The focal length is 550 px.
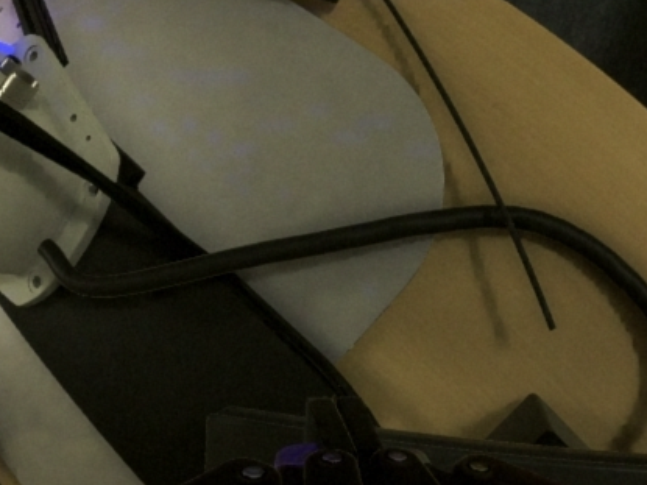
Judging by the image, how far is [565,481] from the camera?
0.179m

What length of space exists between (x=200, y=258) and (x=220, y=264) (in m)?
0.013

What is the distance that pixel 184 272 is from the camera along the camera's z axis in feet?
0.975

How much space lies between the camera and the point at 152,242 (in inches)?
13.22

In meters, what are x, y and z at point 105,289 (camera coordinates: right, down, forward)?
(-0.124, 0.025, 0.298)

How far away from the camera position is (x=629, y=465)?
175mm

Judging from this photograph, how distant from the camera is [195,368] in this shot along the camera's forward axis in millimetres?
322

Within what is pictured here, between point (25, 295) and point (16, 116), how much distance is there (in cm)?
15.2

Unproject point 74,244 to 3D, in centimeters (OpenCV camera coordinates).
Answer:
(-16.4, -0.1, 34.0)

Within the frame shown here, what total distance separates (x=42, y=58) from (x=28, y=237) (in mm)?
142

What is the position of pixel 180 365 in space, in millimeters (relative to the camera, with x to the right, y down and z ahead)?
(-88, 75, 325)

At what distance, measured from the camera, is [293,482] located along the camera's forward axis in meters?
0.114

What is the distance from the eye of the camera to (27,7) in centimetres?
38.3

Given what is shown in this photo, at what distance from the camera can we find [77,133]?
1.135 ft

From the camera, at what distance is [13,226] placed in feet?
1.016

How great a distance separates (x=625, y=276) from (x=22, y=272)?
381 millimetres
